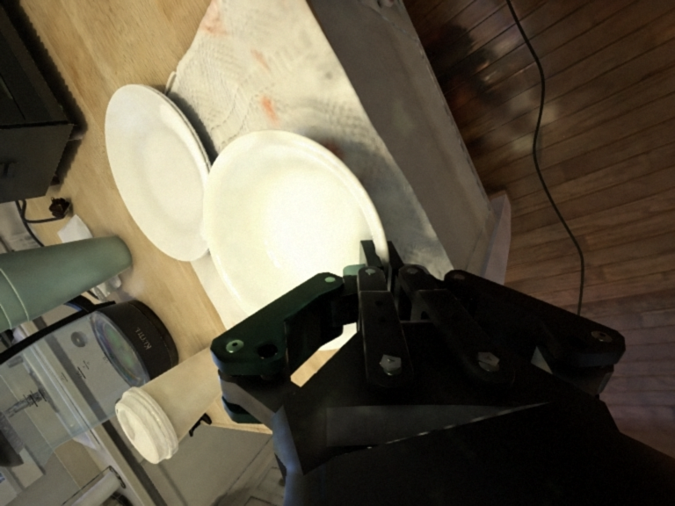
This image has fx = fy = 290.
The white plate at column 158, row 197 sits 334 mm from the camera.
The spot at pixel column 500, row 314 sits 111 mm from the camera.
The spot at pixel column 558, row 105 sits 808 mm from the camera.
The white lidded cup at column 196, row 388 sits 352 mm from the camera.
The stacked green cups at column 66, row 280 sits 372 mm from the camera.
